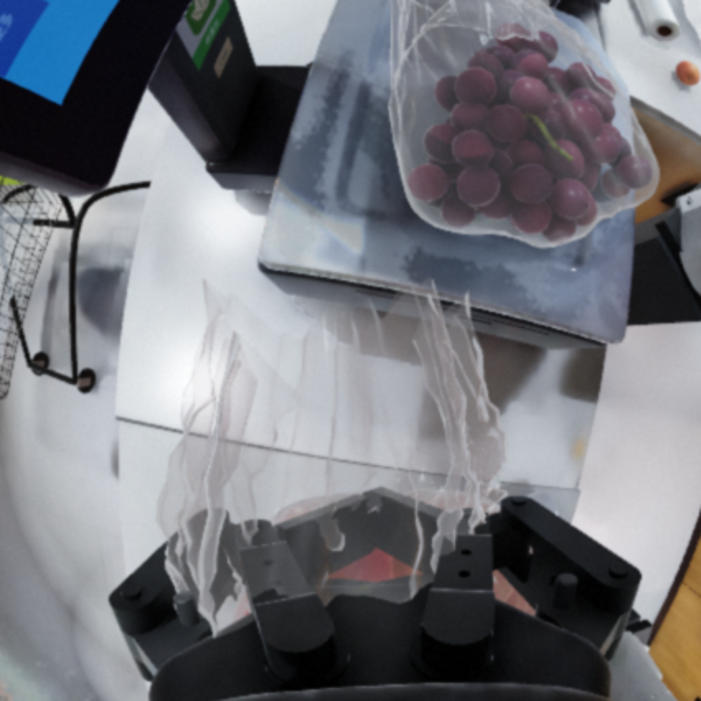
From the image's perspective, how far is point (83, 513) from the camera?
4.166 ft

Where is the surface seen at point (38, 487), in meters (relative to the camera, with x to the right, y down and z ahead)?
(-1.396, 0.549, 1.281)

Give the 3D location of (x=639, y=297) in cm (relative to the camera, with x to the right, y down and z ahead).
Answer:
(47.2, -10.3, 52.5)

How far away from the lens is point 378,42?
0.275 meters

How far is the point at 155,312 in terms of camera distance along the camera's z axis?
43.5 centimetres

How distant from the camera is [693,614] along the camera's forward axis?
0.944 meters

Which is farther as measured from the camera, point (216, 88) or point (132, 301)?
point (132, 301)

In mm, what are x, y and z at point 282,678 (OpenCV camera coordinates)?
(-12, 52, 46)

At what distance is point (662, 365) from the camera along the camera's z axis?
1.177 metres

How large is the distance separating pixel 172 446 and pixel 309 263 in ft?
0.988

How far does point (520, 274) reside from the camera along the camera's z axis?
0.269m

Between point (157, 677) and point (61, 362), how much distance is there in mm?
1656

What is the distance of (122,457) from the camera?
0.437 m

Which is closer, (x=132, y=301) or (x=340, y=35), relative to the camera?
(x=340, y=35)

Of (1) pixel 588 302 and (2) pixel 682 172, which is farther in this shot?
(2) pixel 682 172

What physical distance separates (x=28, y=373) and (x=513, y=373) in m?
1.777

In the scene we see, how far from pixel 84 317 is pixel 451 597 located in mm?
1601

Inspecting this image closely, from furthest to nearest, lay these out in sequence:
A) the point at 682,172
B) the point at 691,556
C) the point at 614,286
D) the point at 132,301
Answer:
the point at 691,556
the point at 682,172
the point at 132,301
the point at 614,286

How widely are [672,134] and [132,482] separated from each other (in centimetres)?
101.0

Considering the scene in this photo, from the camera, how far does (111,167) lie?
102 millimetres

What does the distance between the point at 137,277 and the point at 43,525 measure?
5.443ft

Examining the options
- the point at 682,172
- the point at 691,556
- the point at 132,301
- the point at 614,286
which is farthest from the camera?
the point at 691,556

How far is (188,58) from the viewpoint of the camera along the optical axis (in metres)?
0.211
